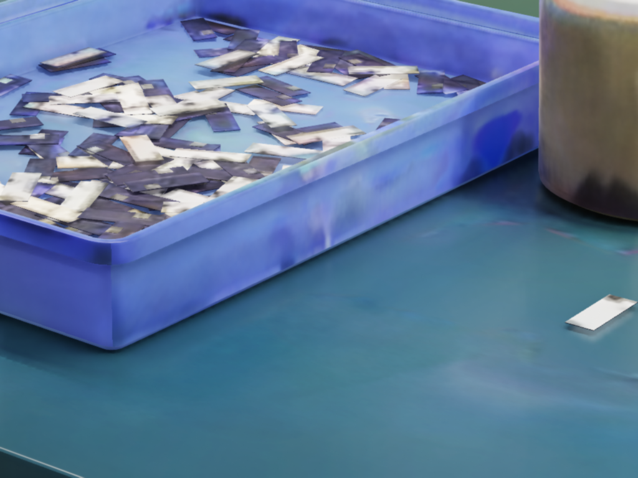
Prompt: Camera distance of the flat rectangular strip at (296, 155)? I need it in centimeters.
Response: Maybe 100.3cm.

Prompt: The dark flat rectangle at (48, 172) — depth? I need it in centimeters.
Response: I'd say 98.4cm.

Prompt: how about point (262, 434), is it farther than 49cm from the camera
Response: yes

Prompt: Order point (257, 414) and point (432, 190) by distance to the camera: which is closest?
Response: Should be point (257, 414).

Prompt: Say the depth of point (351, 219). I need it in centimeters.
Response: Approximately 94.1cm.

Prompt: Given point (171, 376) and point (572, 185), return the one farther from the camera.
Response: My answer is point (572, 185).

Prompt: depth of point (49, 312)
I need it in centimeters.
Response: Around 85.3cm.

